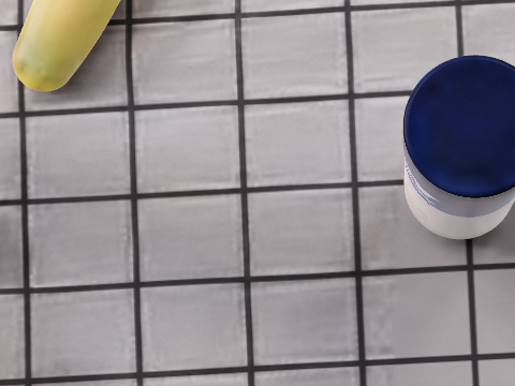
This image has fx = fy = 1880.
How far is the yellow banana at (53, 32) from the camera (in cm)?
78.3
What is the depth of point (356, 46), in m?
0.81
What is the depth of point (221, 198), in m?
0.81
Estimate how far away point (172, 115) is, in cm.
80.9
